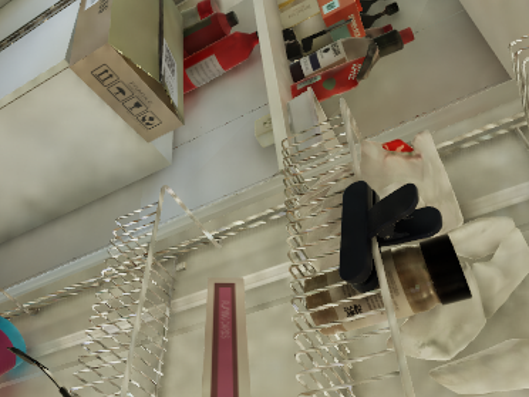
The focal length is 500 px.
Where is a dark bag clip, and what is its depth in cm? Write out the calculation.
Position in the image: (404, 224)
Opposite edges: (340, 256), (417, 187)
Apparent size = sqrt((417 - 340)^2 + (256 - 187)^2) = 103 px
Physical size: about 6.4 cm
Depth = focal length * physical size / apparent size = 500 * 6.4 / 103 = 31.1 cm
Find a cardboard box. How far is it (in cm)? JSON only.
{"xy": [142, 51], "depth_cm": 112.5}
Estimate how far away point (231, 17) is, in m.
1.42
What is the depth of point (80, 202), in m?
1.47
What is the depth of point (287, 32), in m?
1.04
